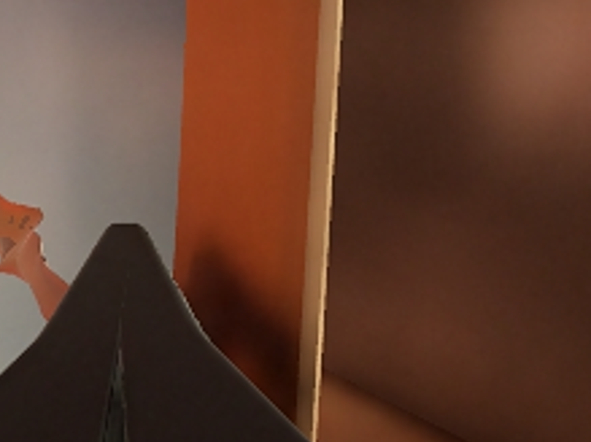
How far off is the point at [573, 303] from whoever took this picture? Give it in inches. 11.4 in
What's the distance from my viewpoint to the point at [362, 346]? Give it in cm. 36.5 cm
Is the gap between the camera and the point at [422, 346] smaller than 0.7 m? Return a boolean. true
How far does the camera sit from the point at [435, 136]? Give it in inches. 13.2 in
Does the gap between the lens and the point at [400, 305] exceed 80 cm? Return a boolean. false
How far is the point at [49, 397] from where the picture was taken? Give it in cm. 7.0 cm
